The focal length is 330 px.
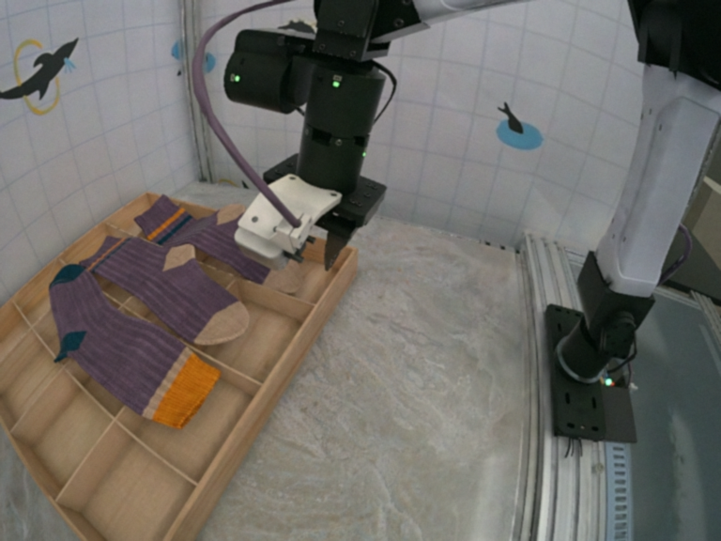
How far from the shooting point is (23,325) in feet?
1.015

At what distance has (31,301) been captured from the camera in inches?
13.05

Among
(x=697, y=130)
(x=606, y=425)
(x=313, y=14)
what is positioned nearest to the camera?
(x=697, y=130)

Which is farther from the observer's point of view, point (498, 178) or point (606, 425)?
point (498, 178)

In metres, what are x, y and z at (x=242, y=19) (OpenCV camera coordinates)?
(-0.229, -0.488, 0.476)

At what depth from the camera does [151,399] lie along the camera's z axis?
0.800ft

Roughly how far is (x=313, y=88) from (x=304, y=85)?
0.026 meters

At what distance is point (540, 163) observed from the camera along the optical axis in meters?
0.499

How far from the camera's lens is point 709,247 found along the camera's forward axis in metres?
0.856

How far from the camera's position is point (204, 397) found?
0.873 ft

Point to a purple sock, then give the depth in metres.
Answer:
(207, 306), 0.330 metres

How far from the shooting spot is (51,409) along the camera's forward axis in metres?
0.225

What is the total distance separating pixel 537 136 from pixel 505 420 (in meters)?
0.450

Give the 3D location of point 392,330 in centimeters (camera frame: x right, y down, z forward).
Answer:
(3.9, 7.2, 39.0)

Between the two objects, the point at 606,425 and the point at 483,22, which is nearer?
the point at 606,425

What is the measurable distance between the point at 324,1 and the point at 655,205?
0.281m

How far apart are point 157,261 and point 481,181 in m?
0.545

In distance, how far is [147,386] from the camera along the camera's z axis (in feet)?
0.815
